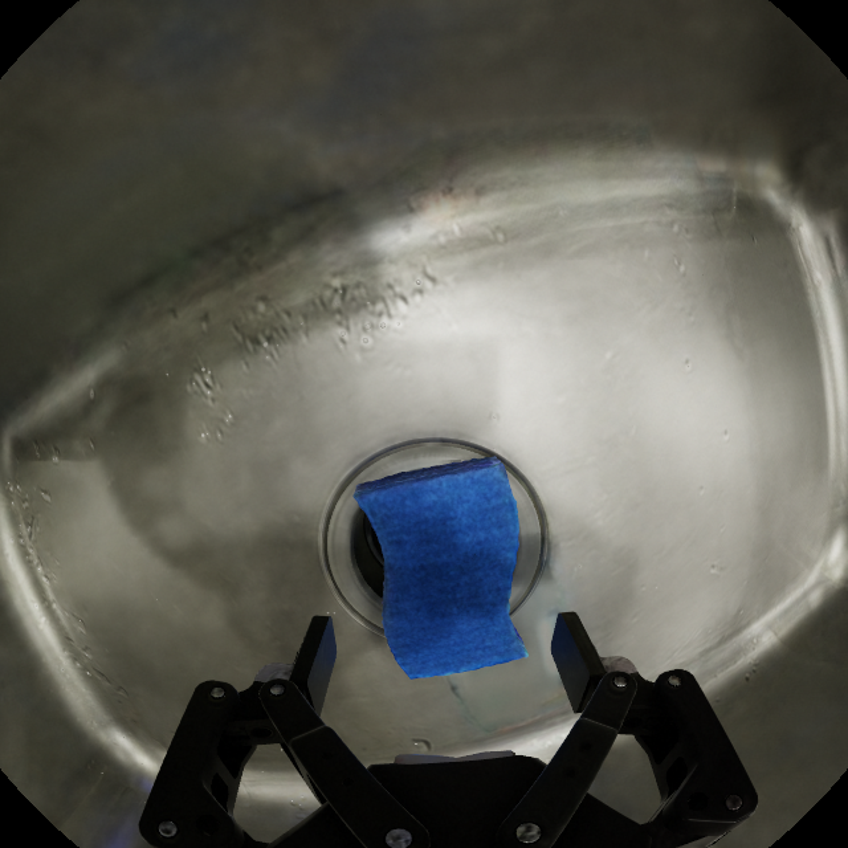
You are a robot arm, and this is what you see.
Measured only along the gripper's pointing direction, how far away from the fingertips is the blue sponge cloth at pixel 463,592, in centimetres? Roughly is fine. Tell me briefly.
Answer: I'd say 2 cm.
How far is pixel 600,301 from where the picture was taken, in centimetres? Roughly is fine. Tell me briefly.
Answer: Roughly 17 cm.
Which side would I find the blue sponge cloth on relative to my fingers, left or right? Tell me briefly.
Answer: Should be right.
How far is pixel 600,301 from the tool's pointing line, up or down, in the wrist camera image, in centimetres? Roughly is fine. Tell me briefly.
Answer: Around 14 cm up, I think.
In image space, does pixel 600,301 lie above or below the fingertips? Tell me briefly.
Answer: In the photo, pixel 600,301 is above the fingertips.
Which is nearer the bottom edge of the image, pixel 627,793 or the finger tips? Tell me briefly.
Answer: Pixel 627,793 is nearer the bottom of the image than the finger tips.
